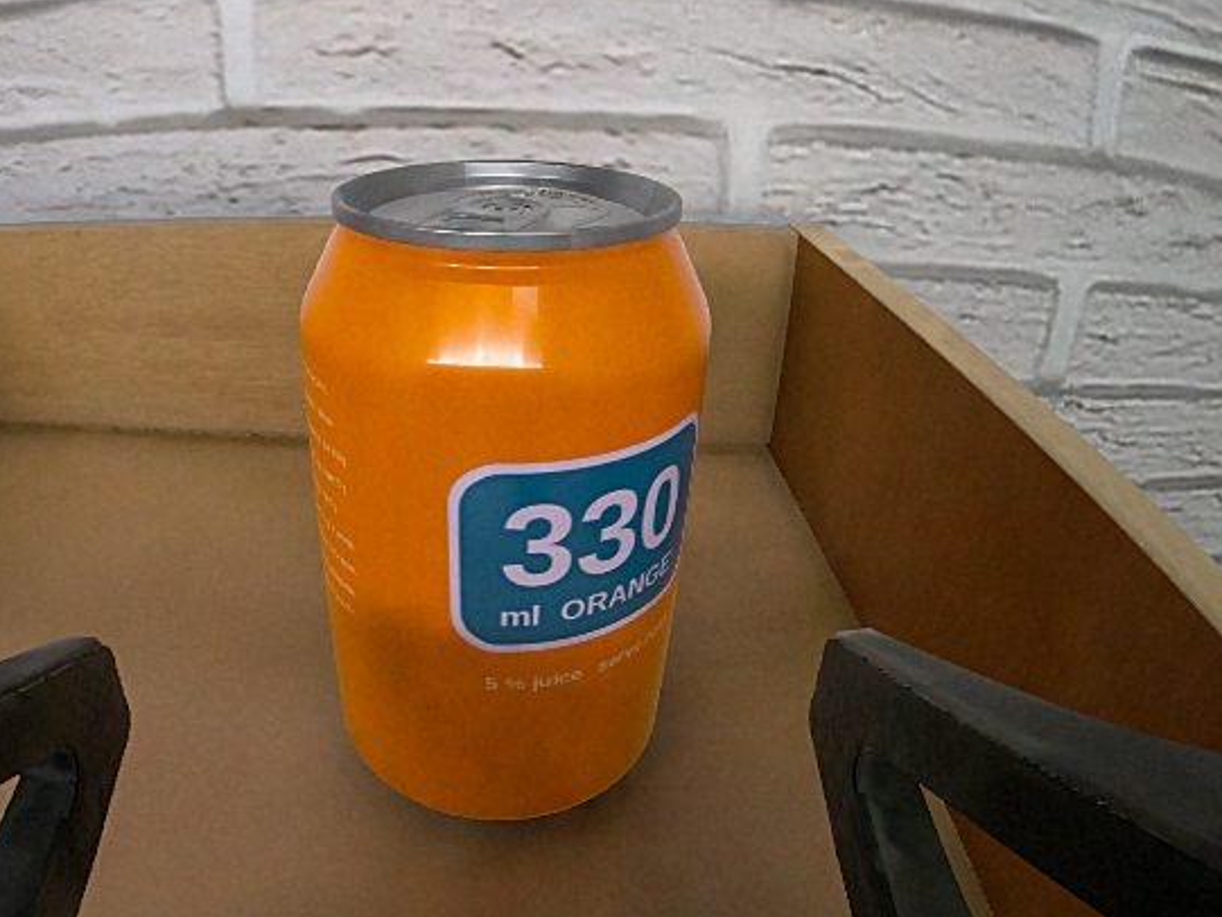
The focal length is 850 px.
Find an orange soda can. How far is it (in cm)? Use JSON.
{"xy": [502, 283], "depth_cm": 10.7}
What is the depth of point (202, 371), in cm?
28.4
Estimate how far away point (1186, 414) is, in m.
0.29
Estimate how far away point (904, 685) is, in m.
0.06
